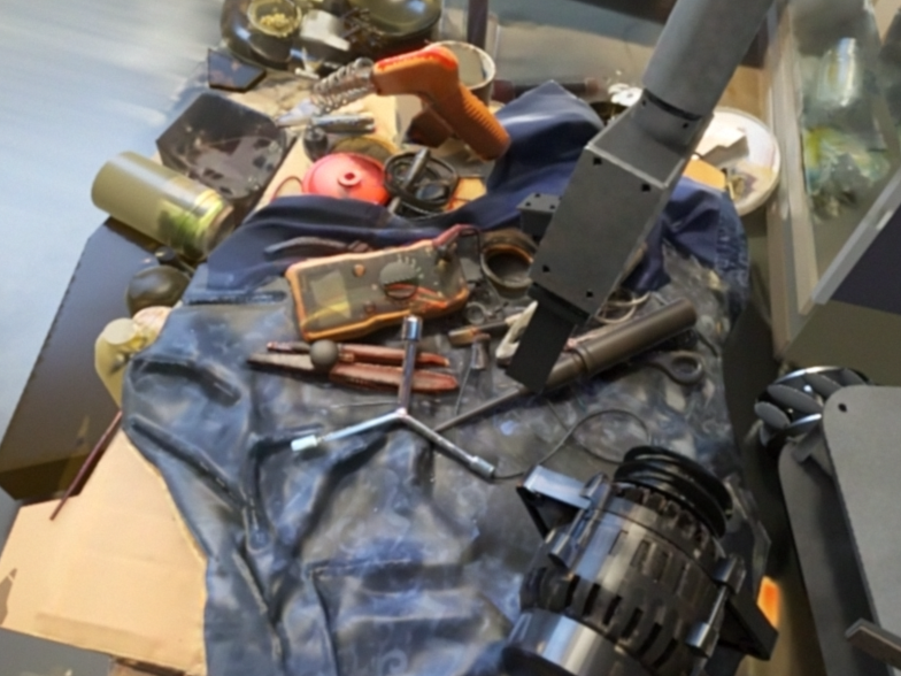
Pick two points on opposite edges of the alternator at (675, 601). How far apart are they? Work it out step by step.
Real size ≈ 16.1 cm
Endpoints: (519, 588), (760, 609)
Size in the image = √((760 − 519)² + (609 − 588)²) = 242 px
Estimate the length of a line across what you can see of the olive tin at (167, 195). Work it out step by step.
Real size ≈ 10.1 cm
Endpoints: (148, 234), (178, 173)
Size in the image = √((178 − 148)² + (234 − 173)²) = 68 px
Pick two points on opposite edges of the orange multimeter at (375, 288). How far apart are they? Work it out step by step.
Real size ≈ 15.3 cm
Endpoints: (295, 308), (461, 268)
Size in the image = √((461 − 295)² + (308 − 268)²) = 171 px
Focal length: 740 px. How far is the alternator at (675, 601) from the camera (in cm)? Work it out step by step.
Depth = focal length × real size / size in the image = 740 × 16.1 / 242 = 49.2 cm
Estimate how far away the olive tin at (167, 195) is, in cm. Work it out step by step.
Depth = focal length × real size / size in the image = 740 × 10.1 / 68 = 109.9 cm
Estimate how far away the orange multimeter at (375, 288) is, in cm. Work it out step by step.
Depth = focal length × real size / size in the image = 740 × 15.3 / 171 = 66.2 cm
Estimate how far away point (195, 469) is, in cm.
57.4
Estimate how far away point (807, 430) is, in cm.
108.1
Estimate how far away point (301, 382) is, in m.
0.647
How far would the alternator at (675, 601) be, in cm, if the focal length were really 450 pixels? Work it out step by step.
Depth = focal length × real size / size in the image = 450 × 16.1 / 242 = 29.9 cm
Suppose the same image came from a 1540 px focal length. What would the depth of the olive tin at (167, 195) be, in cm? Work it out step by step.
Depth = focal length × real size / size in the image = 1540 × 10.1 / 68 = 228.7 cm
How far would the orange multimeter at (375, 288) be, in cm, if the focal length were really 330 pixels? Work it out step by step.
Depth = focal length × real size / size in the image = 330 × 15.3 / 171 = 29.5 cm
